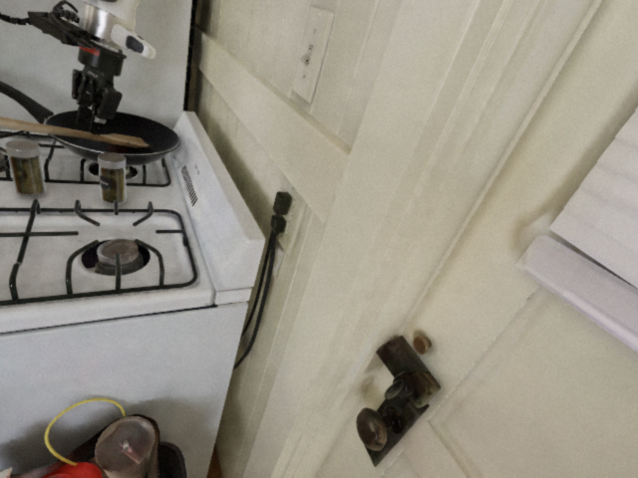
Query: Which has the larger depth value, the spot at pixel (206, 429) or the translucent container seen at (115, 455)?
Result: spot at pixel (206, 429)
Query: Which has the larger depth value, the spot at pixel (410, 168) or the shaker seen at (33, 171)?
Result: shaker seen at (33, 171)
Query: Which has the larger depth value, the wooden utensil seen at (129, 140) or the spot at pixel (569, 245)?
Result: wooden utensil seen at (129, 140)
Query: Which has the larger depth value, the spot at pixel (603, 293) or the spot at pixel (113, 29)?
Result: spot at pixel (113, 29)
